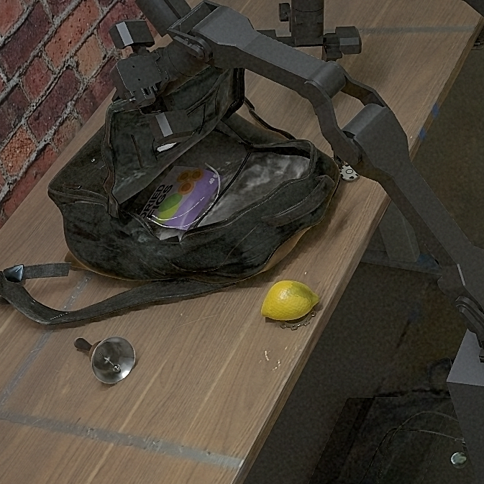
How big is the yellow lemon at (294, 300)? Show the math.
True span ≈ 8.3 cm
Edge pixels: (264, 300), (319, 300)
Apparent span = 319 - 264 = 55 px
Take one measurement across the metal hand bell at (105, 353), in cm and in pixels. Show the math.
True span ≈ 6.7 cm
Edge pixels: (91, 364), (127, 339)
Apparent span = √((127 - 91)² + (364 - 339)²) = 44 px
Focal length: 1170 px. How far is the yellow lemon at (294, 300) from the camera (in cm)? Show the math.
Distance = focal length · true span / apparent span = 1170 · 8.3 / 55 = 176.6 cm
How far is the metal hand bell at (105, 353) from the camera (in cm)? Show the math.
Distance = focal length · true span / apparent span = 1170 · 6.7 / 44 = 178.2 cm
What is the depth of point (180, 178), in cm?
198.8
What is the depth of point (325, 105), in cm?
146.1
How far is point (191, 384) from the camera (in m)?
1.748
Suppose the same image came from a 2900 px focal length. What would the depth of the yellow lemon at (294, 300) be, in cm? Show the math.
Distance = focal length · true span / apparent span = 2900 · 8.3 / 55 = 437.6 cm
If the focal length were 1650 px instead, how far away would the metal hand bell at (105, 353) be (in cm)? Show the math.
Distance = focal length · true span / apparent span = 1650 · 6.7 / 44 = 251.2 cm
